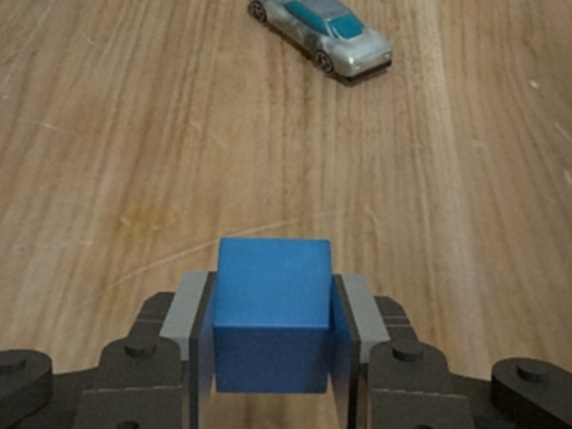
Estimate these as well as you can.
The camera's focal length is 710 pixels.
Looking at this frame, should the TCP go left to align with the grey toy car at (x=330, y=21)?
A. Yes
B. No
B

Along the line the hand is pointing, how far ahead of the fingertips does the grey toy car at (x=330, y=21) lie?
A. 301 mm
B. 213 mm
B

